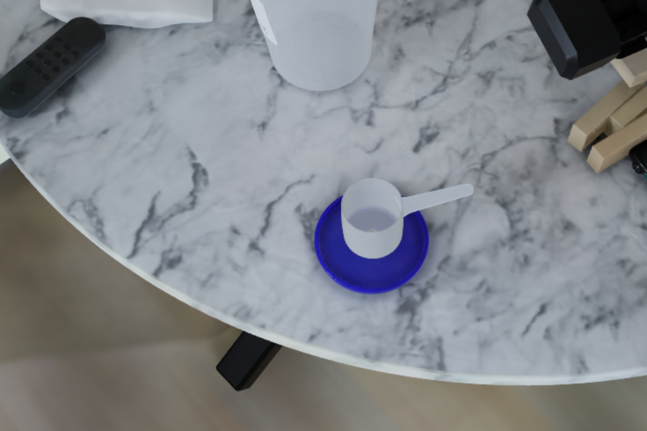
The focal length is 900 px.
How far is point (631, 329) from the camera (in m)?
0.66
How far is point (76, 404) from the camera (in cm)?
137.4
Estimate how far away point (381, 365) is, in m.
0.65
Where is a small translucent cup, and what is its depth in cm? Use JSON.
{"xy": [381, 215], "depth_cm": 69.1}
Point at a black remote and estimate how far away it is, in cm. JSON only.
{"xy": [82, 45], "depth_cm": 74.3}
